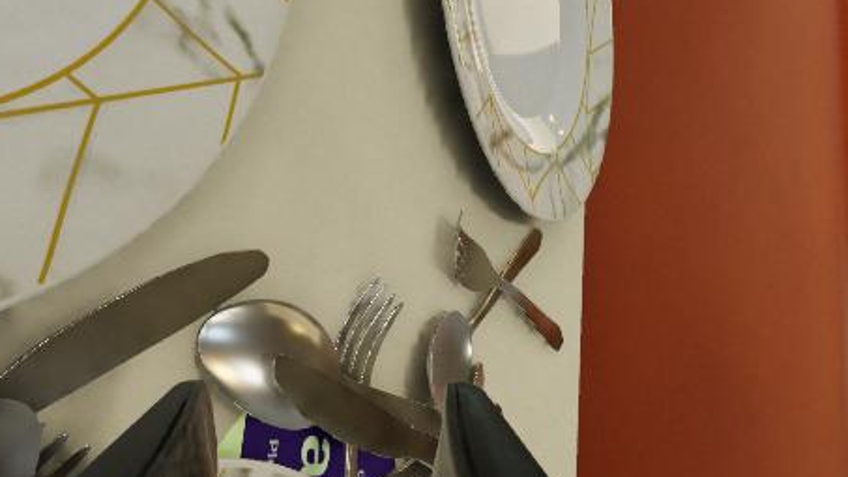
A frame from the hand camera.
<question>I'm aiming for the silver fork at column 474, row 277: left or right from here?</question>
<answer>right</answer>
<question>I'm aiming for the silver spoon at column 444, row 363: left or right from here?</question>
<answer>right</answer>
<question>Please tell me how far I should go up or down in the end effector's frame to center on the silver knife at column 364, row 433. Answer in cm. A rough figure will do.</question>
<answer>down by 12</answer>
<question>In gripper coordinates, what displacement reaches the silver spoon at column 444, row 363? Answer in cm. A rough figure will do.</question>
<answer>right by 4 / down by 16 / forward by 19</answer>
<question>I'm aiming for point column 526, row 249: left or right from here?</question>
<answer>right</answer>
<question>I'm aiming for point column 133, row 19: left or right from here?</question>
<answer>left</answer>
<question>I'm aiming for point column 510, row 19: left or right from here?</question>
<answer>right</answer>
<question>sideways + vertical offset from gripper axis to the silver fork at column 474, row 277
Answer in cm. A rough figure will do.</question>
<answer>right by 6 / down by 14</answer>
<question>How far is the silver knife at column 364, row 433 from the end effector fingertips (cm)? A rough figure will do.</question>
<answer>17</answer>
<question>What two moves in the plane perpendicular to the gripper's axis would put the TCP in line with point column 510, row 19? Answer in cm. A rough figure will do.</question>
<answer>right by 8 / down by 4</answer>
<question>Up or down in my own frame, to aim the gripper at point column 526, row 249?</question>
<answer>down</answer>
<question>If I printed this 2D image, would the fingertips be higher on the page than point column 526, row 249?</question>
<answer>no</answer>
